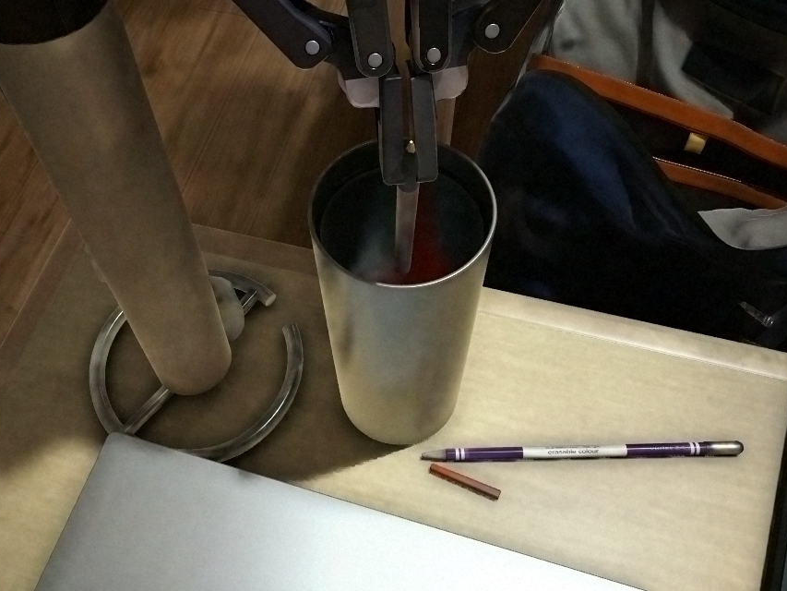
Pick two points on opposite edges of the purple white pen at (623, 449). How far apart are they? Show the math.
Real span ≈ 18.4 cm
Edge pixels: (421, 455), (743, 447)
Span in pixels = sqrt((743 - 421)^2 + (455 - 447)^2) = 322 px
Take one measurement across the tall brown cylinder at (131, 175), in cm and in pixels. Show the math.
Real span ≈ 4.8 cm
Edge pixels: (66, 209), (168, 157)
Span in pixels = sqrt((168 - 66)^2 + (209 - 157)^2) = 114 px
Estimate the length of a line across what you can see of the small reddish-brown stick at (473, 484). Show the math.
Real span ≈ 4.2 cm
Edge pixels: (430, 467), (499, 495)
Span in pixels = sqrt((499 - 430)^2 + (495 - 467)^2) = 74 px
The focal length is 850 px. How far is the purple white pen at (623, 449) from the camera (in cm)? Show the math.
Depth = focal length * real span / span in pixels = 850 * 18.4 / 322 = 48.6 cm
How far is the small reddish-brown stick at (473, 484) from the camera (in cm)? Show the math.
Depth = focal length * real span / span in pixels = 850 * 4.2 / 74 = 48.2 cm
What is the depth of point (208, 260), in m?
0.578
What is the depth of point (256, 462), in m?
0.503
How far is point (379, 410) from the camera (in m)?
0.458
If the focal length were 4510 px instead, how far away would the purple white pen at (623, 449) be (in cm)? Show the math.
Depth = focal length * real span / span in pixels = 4510 * 18.4 / 322 = 257.7 cm
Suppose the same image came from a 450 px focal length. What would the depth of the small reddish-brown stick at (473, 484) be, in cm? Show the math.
Depth = focal length * real span / span in pixels = 450 * 4.2 / 74 = 25.5 cm
